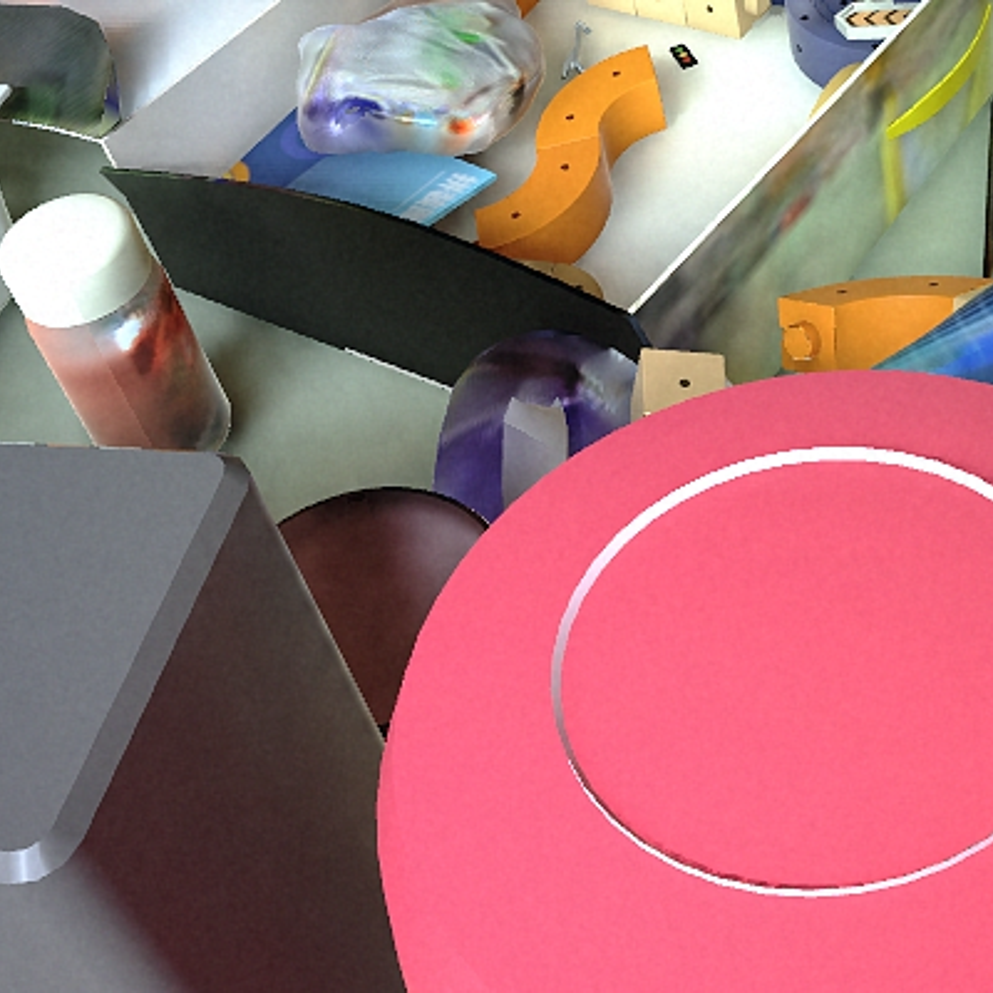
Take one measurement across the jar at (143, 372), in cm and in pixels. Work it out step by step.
Real size ≈ 6.3 cm
Opposite edges: (74, 407), (200, 344)
Size in pixels = √((200 − 74)² + (407 − 344)²) = 141 px
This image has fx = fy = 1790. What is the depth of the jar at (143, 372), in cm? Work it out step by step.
Distance = focal length × real size / size in pixels = 1790 × 6.3 / 141 = 80.0 cm
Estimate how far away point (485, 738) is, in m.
0.32
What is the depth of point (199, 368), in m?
0.83
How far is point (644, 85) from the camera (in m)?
0.93
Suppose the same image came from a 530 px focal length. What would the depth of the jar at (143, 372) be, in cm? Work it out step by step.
Distance = focal length × real size / size in pixels = 530 × 6.3 / 141 = 23.7 cm
